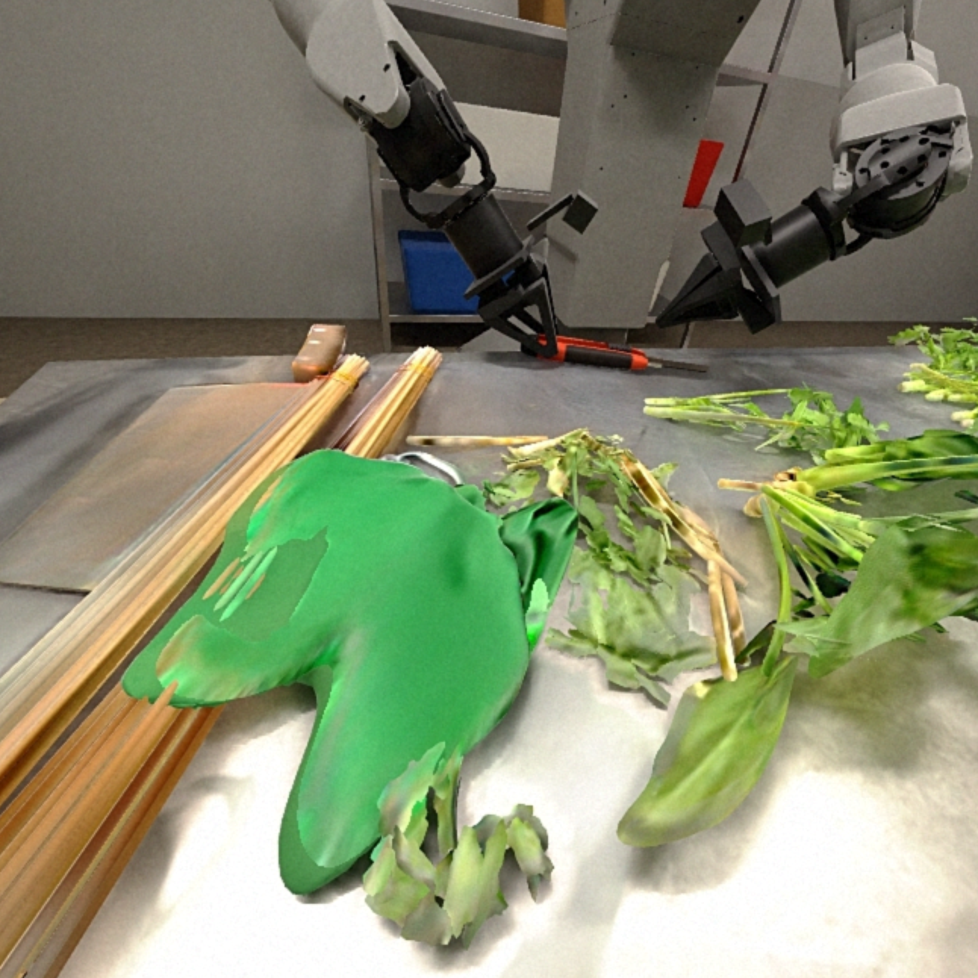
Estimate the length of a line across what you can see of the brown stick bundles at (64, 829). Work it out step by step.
Real size ≈ 3.9 cm
Edges: (15, 799), (125, 867)
Size in the image = √((125 − 15)² + (867 − 799)²) = 129 px
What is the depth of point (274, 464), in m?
0.278
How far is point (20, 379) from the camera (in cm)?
150.0
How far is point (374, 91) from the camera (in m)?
0.364
